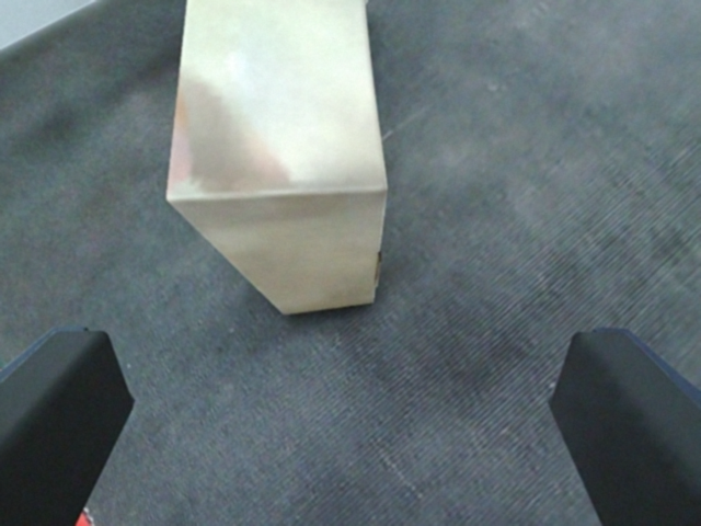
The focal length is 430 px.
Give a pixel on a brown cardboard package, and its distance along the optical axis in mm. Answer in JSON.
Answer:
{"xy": [268, 191], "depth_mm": 107}

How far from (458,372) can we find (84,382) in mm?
206

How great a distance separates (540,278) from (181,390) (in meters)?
0.219

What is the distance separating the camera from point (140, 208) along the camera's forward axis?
10.55 inches

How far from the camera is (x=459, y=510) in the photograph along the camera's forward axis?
0.732 feet

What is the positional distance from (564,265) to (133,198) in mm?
272

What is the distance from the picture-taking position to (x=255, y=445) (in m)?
0.230

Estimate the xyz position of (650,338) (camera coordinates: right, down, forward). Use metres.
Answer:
(0.176, 0.044, 0.253)

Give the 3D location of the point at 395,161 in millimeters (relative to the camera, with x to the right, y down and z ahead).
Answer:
(30, -67, 283)

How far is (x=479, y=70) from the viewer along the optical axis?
1.006ft

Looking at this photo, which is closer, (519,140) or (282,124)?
(282,124)

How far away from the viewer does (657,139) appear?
294 mm

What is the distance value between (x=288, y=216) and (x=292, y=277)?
0.064 m

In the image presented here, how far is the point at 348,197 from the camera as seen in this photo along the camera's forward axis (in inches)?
4.32

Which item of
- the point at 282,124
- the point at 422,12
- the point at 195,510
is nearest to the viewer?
the point at 282,124

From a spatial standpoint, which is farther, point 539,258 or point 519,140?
point 519,140

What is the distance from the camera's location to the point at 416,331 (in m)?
0.250

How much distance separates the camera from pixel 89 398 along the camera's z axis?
7.4cm
